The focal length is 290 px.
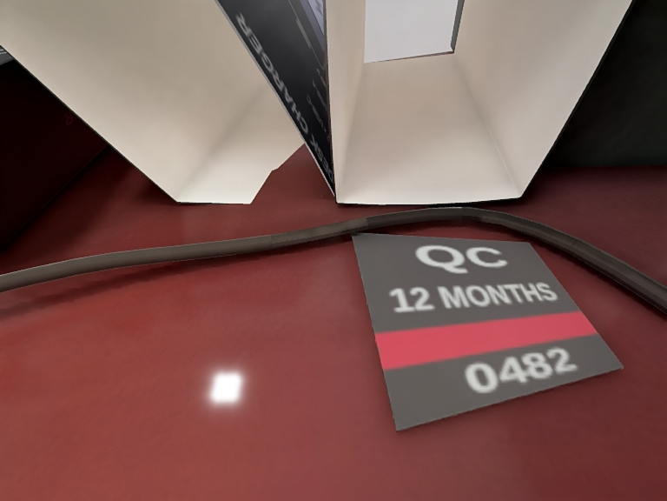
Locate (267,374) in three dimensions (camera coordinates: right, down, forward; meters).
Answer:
(-0.019, 0.035, 0.083)

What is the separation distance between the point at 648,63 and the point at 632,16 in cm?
1.9

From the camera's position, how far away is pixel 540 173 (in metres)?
0.129

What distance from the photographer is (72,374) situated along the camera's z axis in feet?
0.291

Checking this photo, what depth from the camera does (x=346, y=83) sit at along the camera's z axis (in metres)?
0.135

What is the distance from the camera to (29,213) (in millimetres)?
137

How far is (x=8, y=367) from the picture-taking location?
9.2 cm

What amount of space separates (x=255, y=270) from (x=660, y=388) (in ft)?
0.384

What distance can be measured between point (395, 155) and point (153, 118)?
115mm

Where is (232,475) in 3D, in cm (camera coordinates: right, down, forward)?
(-2.3, 5.2, 6.8)

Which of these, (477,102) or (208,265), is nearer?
(208,265)

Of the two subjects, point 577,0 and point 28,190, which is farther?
point 28,190

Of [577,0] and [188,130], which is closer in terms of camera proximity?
[577,0]

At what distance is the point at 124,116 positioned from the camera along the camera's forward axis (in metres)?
0.124

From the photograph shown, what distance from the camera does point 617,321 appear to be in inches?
3.28

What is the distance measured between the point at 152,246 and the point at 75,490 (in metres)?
0.080

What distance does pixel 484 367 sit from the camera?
0.076m
